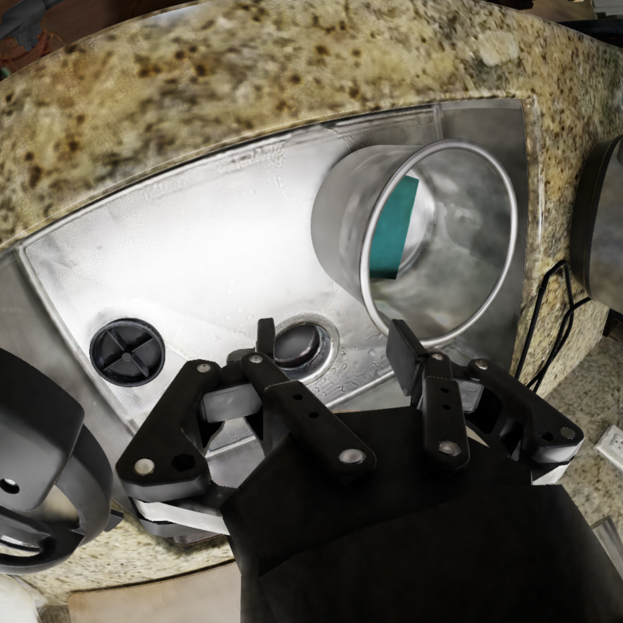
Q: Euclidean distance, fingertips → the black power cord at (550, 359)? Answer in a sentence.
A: The Euclidean distance from the gripper fingertips to the black power cord is 44.6 centimeters.
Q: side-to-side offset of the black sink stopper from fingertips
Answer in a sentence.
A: The sideways correction needed to align the end effector with the black sink stopper is 19.0 centimeters to the left.
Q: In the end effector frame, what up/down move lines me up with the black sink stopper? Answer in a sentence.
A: In the wrist camera image, the vertical offset of the black sink stopper from the gripper's pointing line is 9.0 centimeters down.
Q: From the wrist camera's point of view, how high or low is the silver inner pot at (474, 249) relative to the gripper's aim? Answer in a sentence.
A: In the gripper's own frame, the silver inner pot's up/down displacement from the approach line is 0.5 centimeters up.
